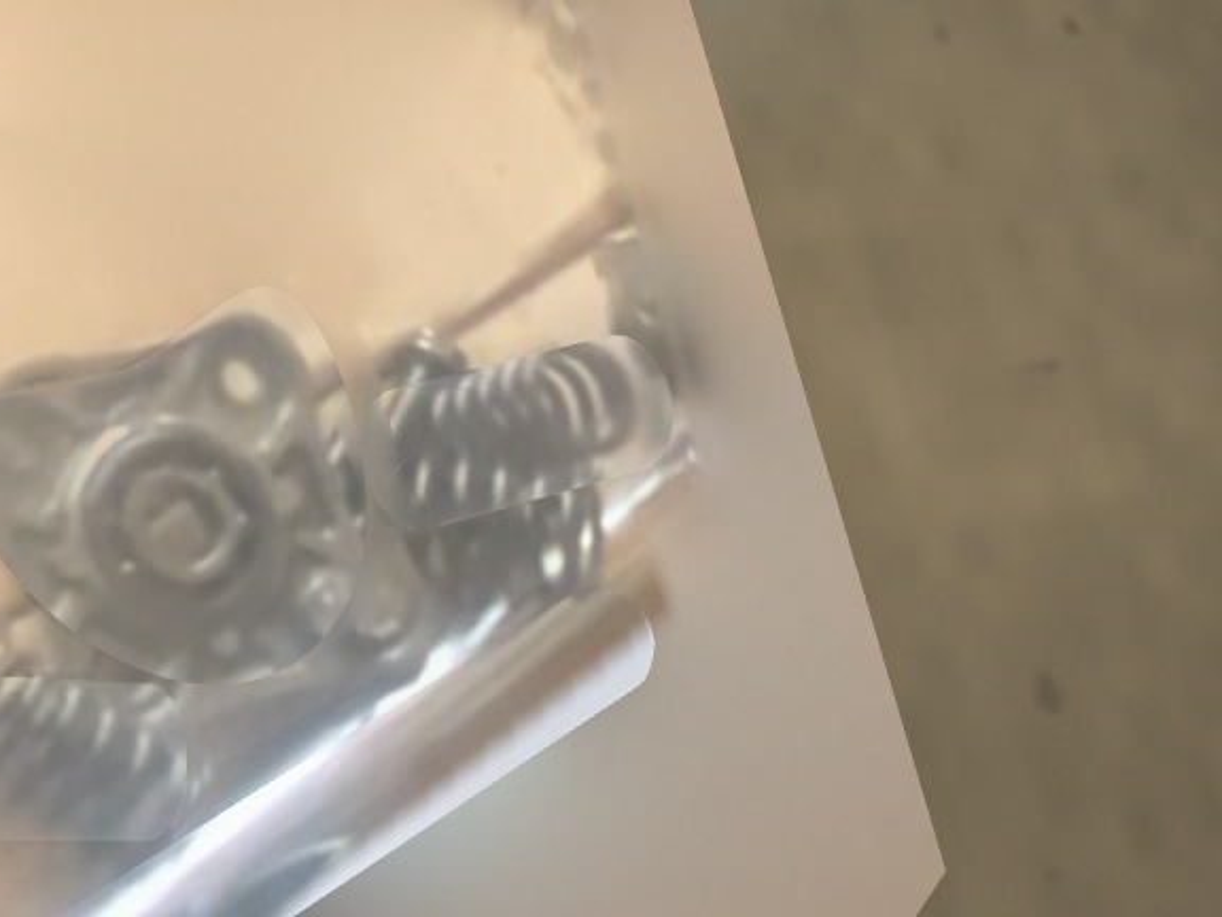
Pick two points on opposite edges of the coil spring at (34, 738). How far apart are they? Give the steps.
Physical size ≈ 2.4 cm
Edge pixels: (31, 840), (36, 677)
Apparent size = sqrt((36 - 31)^2 + (840 - 677)^2) = 163 px
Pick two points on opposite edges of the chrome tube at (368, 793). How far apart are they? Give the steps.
Physical size ≈ 1.9 cm
Edge pixels: (336, 741), (400, 844)
Apparent size = sqrt((400 - 336)^2 + (844 - 741)^2) = 121 px
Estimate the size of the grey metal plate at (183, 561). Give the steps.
Physical size ≈ 5.4 cm
Edge pixels: (123, 369), (256, 679)
Apparent size = sqrt((256 - 123)^2 + (679 - 369)^2) = 337 px
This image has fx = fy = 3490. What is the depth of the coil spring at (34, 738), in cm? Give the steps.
Distance from the camera = focal length * physical size / apparent size = 3490 * 2.4 / 163 = 51.4 cm
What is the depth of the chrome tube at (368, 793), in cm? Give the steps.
Distance from the camera = focal length * physical size / apparent size = 3490 * 1.9 / 121 = 54.8 cm
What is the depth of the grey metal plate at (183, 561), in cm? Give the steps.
Distance from the camera = focal length * physical size / apparent size = 3490 * 5.4 / 337 = 55.9 cm
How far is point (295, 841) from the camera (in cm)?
52.1
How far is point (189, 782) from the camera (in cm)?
54.2
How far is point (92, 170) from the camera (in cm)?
57.0
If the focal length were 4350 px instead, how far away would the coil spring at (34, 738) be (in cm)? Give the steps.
Distance from the camera = focal length * physical size / apparent size = 4350 * 2.4 / 163 = 64.0 cm
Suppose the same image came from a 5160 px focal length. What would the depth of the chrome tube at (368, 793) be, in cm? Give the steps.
Distance from the camera = focal length * physical size / apparent size = 5160 * 1.9 / 121 = 81.0 cm
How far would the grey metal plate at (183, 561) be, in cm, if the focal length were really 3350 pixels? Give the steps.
Distance from the camera = focal length * physical size / apparent size = 3350 * 5.4 / 337 = 53.7 cm
